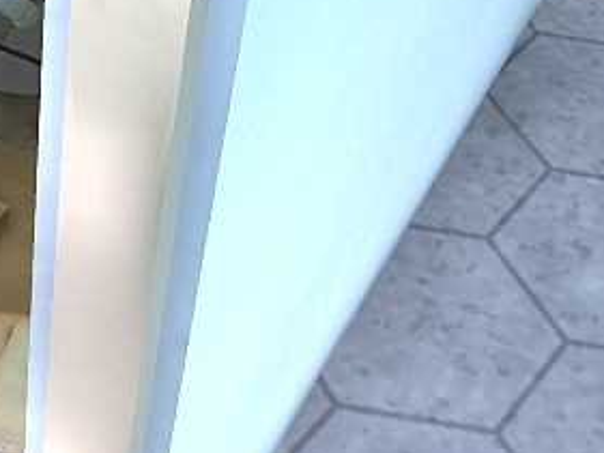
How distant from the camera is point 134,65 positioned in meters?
0.702

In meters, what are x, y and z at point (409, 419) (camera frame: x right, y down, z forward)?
(0.114, 0.207, 1.487)

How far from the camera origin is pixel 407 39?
1.154m

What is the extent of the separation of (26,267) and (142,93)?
82.8 cm

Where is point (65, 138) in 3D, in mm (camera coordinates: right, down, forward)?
(-131, -49, 755)

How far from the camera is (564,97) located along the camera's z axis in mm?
1944

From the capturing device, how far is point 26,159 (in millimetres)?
1625

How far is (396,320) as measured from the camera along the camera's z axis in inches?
62.51

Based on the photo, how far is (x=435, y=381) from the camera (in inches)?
60.34

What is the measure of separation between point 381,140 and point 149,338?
45.6cm

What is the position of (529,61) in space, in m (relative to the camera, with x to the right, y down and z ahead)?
(0.318, -0.232, 1.993)

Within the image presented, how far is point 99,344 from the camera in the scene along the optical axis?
855 mm

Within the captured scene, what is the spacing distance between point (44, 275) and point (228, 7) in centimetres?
26.9

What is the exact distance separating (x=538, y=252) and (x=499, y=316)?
0.425 feet

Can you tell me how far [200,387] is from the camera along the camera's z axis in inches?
37.31

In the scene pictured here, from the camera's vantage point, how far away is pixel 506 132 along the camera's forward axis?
6.131 ft

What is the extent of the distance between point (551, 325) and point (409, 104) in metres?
0.432
